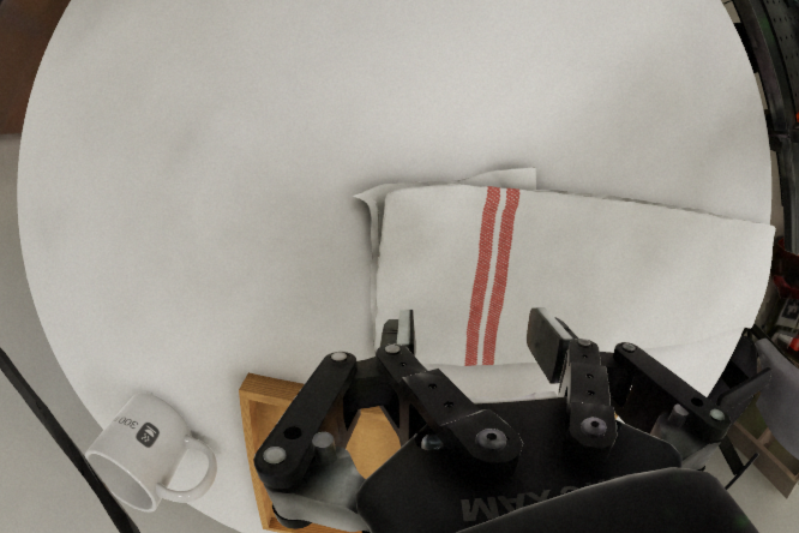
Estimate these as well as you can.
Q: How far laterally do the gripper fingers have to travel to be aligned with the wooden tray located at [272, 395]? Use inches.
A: left: 5.5 inches
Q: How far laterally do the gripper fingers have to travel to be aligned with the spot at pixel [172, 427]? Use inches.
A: left: 10.2 inches
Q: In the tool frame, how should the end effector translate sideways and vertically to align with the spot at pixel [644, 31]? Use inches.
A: right: 6.8 inches, up: 8.3 inches
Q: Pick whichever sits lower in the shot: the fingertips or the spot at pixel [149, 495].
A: the spot at pixel [149, 495]
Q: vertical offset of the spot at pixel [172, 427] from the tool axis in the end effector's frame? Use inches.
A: down: 5.7 inches
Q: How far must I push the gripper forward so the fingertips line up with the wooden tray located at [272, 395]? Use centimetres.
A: around 4.8 centimetres
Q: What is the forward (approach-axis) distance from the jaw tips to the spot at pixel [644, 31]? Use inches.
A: around 3.6 inches
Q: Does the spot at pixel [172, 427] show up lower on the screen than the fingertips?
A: yes
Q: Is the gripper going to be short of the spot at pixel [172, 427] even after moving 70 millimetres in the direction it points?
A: no
